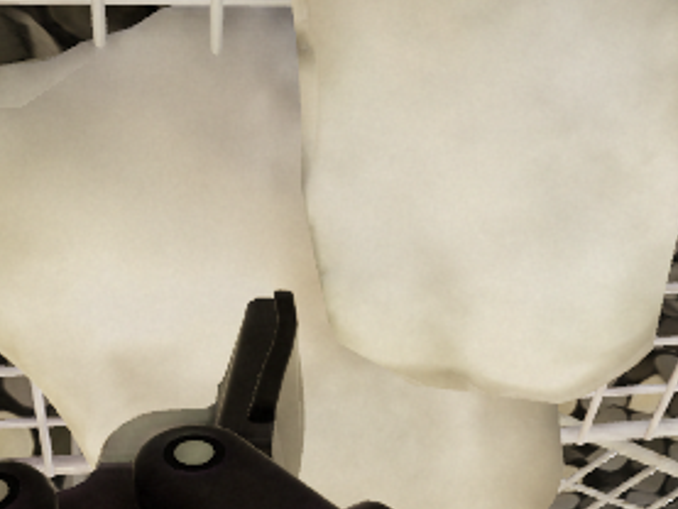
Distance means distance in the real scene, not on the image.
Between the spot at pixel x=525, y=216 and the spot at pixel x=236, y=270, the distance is 104 mm.
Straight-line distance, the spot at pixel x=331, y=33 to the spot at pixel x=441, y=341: 67 mm.
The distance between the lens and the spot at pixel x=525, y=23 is 191 mm.
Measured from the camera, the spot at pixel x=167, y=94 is 274 mm away.
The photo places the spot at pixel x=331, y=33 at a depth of 203 mm.
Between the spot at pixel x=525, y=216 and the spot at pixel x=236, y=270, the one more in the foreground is the spot at pixel x=525, y=216.
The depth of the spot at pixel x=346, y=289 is 227 mm.
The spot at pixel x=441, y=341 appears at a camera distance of 229 mm.
